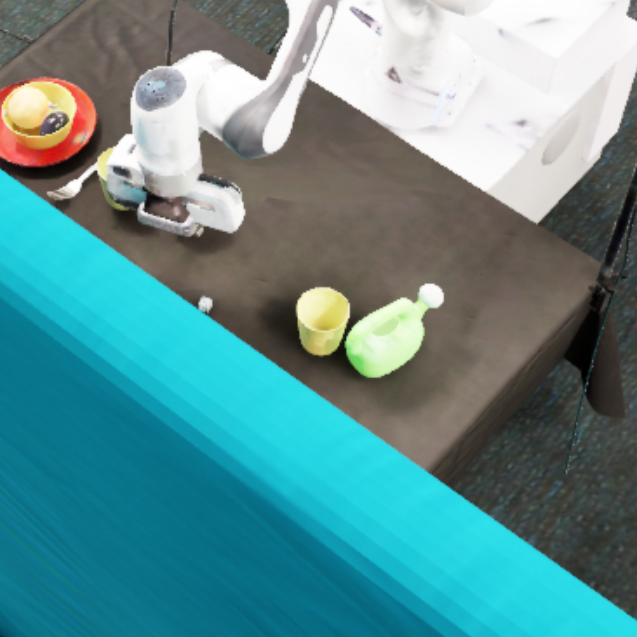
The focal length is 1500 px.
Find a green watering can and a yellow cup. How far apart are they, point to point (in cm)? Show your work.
Green watering can: pixel (378, 345), depth ≈ 208.1 cm
Yellow cup: pixel (328, 321), depth ≈ 218.6 cm
Gap across the image ≈ 6.3 cm
Depth gap = 218.6 - 208.1 = 10.5 cm
Distance = √(gap across the image² + depth gap²) = √(6.3² + 10.5²) = 12.2 cm
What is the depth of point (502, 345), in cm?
216.4
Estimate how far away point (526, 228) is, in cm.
228.5
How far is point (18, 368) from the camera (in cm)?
108.5
